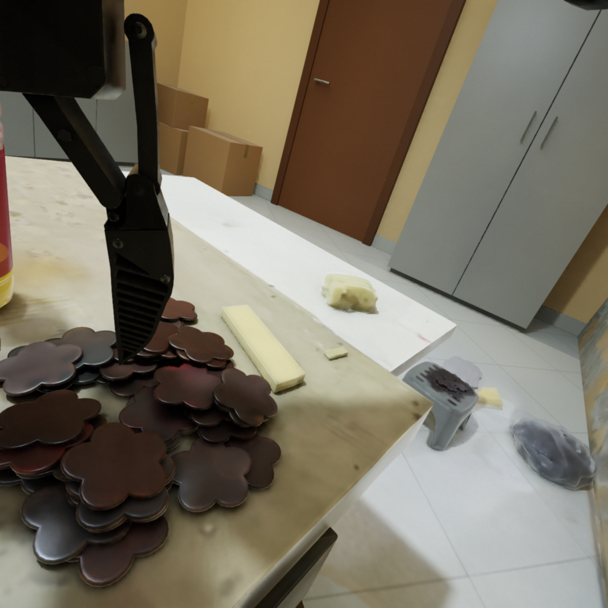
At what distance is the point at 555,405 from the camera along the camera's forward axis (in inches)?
61.75

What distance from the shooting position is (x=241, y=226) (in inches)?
21.07

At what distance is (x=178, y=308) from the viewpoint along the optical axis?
0.966ft

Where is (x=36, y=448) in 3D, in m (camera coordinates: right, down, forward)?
(-0.112, 0.061, 0.156)

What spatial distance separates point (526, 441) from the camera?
1.18 meters

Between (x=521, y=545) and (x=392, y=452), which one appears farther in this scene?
(x=521, y=545)

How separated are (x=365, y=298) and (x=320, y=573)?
0.63 m

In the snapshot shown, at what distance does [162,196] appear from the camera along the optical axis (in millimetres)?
160

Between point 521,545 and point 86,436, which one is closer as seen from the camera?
point 86,436

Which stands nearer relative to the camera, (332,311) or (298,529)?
(298,529)

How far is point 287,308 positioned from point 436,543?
2.638 feet

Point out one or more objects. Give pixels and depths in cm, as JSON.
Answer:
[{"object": "long yellow block", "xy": [259, 348], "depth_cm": 27.1}, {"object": "grey bag", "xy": [554, 453], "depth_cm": 113.1}, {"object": "flower-shaped disc", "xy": [97, 568], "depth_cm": 13.5}]

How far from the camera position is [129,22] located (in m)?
0.11

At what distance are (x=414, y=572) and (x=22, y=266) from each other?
2.927 ft

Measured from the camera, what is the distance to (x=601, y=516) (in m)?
1.05

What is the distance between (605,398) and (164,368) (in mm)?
1837

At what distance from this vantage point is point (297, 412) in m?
0.24

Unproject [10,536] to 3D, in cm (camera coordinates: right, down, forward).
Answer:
(-10.9, 8.6, 13.8)
